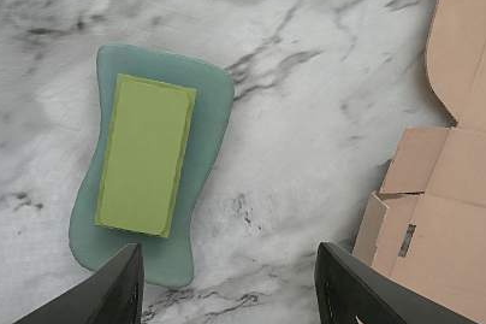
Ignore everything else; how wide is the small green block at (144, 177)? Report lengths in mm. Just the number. 32
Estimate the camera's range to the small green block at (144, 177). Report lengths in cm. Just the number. 18.8
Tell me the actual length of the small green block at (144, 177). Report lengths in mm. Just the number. 62
